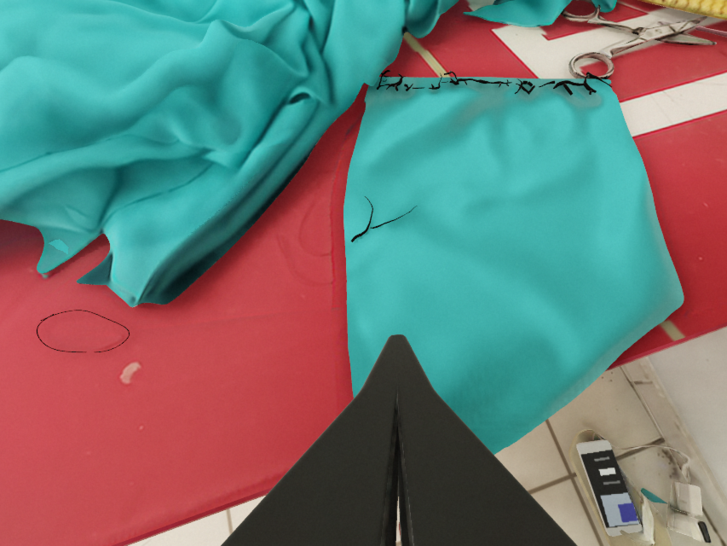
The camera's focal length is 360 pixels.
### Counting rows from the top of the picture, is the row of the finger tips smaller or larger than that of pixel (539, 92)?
larger

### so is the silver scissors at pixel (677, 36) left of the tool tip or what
no

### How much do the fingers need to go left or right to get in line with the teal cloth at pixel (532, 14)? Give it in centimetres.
right by 8.2cm

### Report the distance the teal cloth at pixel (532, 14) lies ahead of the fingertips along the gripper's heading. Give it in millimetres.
185mm

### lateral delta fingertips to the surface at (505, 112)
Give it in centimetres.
right by 5.7cm

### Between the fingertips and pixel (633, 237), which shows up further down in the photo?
the fingertips

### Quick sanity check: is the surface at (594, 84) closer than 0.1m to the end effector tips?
no

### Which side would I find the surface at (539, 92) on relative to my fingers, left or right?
right

